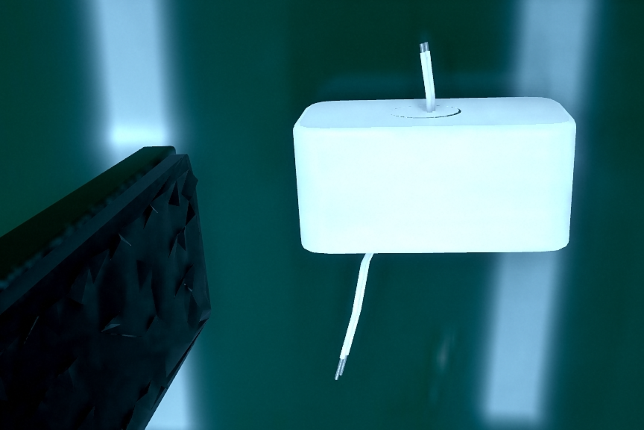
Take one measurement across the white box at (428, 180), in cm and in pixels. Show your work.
Real span ≈ 4.1 cm
Opposite edges: (309, 250), (560, 104)
Span in pixels = sqrt((560 - 309)^2 + (250 - 104)^2) = 290 px
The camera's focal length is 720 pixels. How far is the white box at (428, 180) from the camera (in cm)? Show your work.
Depth = focal length * real span / span in pixels = 720 * 4.1 / 290 = 10.2 cm
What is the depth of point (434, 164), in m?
0.10
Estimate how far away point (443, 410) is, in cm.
13.5
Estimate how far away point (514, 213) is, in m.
0.10
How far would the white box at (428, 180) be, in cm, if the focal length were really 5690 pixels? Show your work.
Depth = focal length * real span / span in pixels = 5690 * 4.1 / 290 = 80.4 cm
